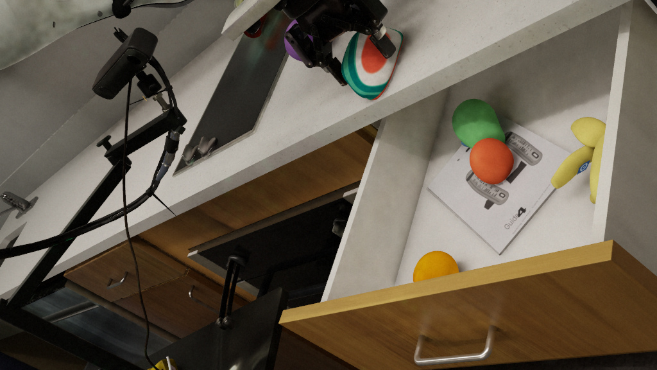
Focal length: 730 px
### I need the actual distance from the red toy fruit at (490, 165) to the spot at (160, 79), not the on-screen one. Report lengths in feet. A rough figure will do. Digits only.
5

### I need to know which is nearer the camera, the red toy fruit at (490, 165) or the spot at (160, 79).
red toy fruit at (490, 165)

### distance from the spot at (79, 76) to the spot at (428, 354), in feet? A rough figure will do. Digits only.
6

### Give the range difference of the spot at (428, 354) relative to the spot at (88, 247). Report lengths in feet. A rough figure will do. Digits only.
-3

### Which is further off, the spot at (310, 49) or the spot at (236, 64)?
spot at (236, 64)

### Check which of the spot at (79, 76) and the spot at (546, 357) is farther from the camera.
spot at (79, 76)

